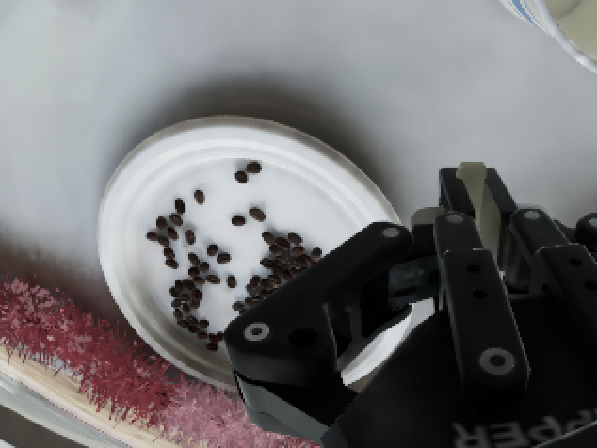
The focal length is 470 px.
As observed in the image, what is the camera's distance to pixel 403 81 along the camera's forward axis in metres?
0.249

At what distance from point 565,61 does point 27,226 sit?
1.359 ft

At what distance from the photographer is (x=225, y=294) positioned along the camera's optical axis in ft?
1.099

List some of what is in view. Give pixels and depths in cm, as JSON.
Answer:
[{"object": "white plate", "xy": [170, 164], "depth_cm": 28.0}, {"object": "red tinsel garland", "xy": [102, 362], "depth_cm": 34.8}]

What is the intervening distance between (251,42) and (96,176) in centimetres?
14.9

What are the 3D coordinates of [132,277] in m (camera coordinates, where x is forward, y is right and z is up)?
(0.330, -0.123, -0.040)

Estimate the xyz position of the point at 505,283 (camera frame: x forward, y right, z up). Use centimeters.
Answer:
(12.8, 6.1, -1.9)

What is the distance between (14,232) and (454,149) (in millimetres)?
359

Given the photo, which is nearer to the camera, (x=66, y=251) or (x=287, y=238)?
(x=287, y=238)

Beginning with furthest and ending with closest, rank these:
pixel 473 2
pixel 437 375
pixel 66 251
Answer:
pixel 66 251
pixel 473 2
pixel 437 375

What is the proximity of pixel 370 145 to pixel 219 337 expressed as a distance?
18.7 cm

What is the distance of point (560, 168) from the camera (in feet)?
0.832

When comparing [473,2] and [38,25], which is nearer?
[473,2]

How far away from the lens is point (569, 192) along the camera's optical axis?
0.259m

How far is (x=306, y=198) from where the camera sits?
0.946ft

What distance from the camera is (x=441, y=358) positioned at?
0.082 meters

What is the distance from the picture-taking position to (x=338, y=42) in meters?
0.245

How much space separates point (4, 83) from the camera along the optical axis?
296 mm
